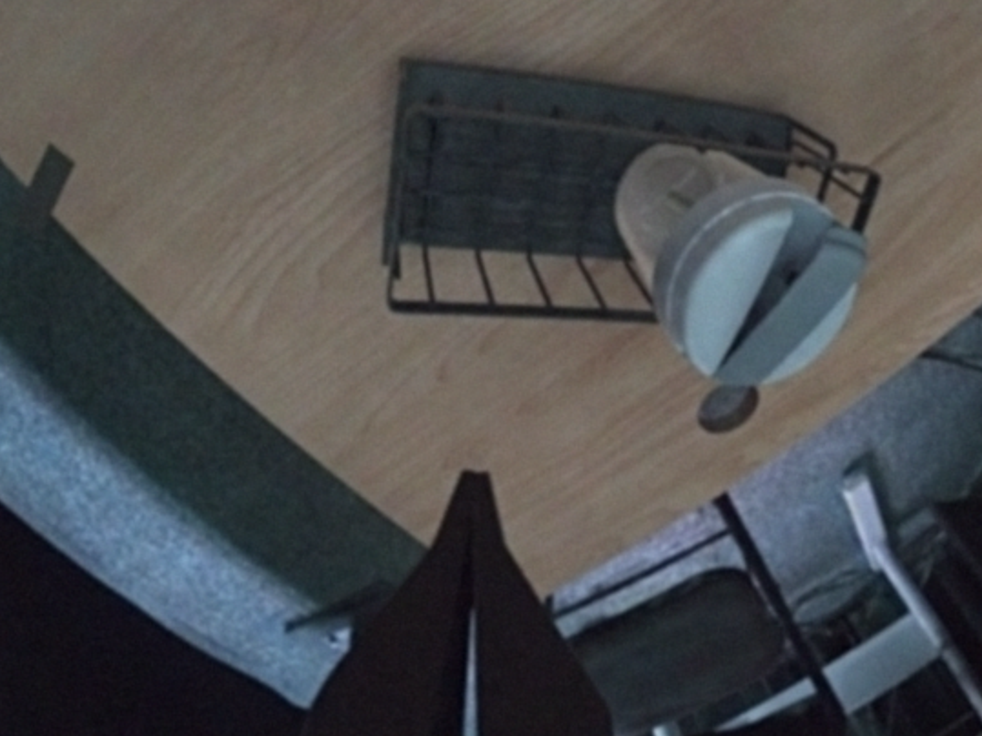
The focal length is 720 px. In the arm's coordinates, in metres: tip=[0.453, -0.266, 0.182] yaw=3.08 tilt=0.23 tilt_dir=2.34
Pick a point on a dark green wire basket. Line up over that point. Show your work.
Dark green wire basket: pixel (571, 141)
Spot straight below the gripper: (421, 191)
Offset right in the picture ≈ 0.079 m
Offset up in the picture ≈ 0.019 m
Picture right, in the arm's axes = (cos(yaw), sin(yaw)) = (cos(3.08), sin(3.08)) = (-0.998, 0.062)
Picture up, in the arm's axes = (-sin(yaw), cos(yaw)) = (-0.062, -0.998)
Move = offset right × picture right + offset up × picture up = 0.079 × (-0.998, 0.062) + 0.019 × (-0.062, -0.998) = (-0.080, -0.014) m
Target = tip + move = (0.453, -0.266) + (-0.080, -0.014) = (0.373, -0.280) m
Length of the move = √((-0.080)² + (-0.014)²) = 0.081 m
Lined up before moving (within 0.02 m)? 0.081 ≥ 0.02, so no
